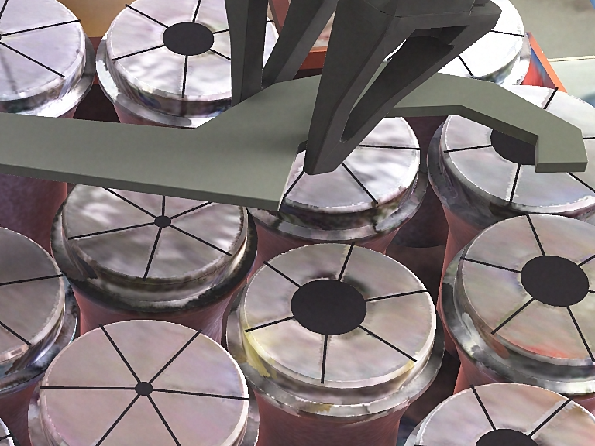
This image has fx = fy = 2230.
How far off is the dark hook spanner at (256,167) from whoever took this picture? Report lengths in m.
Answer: 0.724 m
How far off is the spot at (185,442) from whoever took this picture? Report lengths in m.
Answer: 0.708 m
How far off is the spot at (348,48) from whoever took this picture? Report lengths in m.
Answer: 0.699 m
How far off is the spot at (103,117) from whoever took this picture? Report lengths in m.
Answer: 0.931 m
